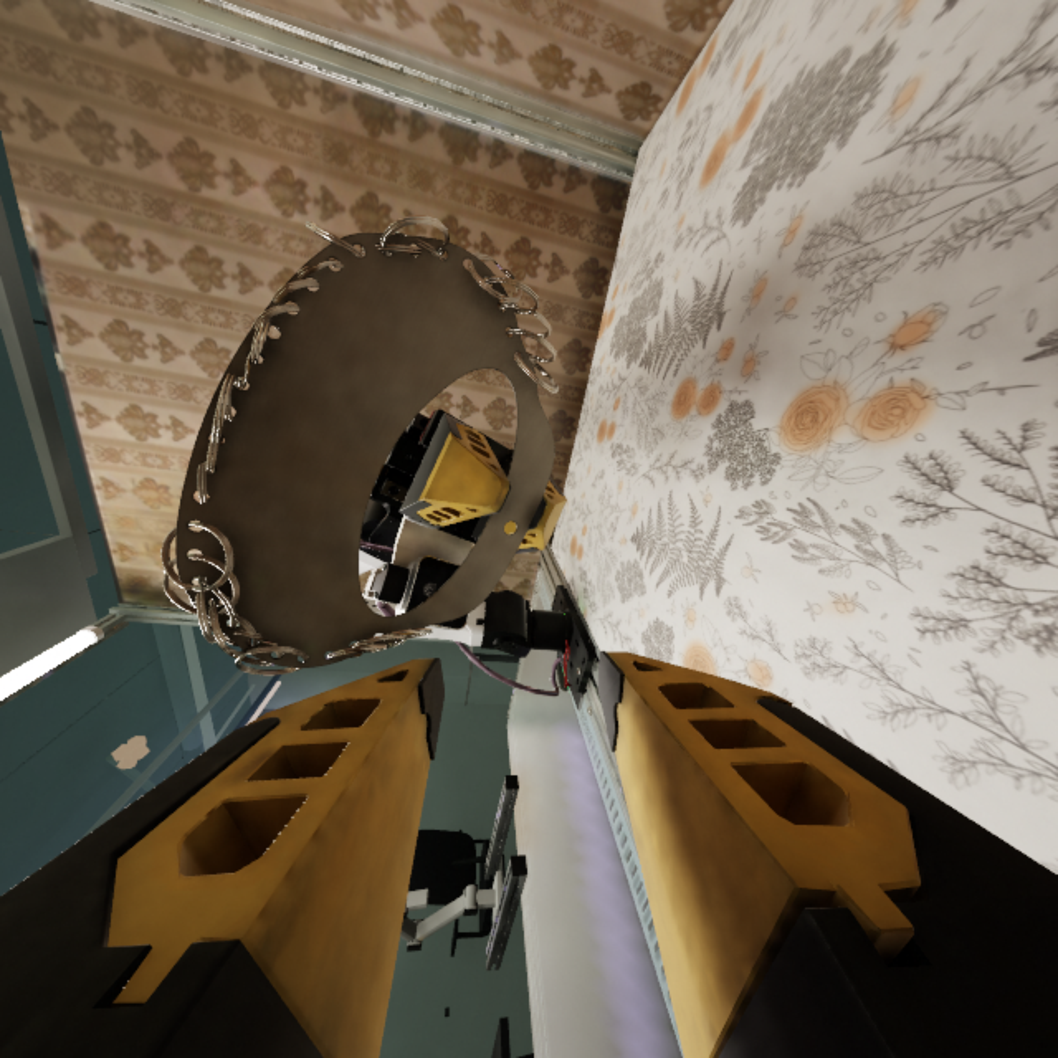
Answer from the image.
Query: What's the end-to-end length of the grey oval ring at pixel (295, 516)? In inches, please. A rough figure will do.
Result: Around 7 inches.
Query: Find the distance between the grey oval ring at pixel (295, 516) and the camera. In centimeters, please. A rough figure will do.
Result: Around 12 centimeters.
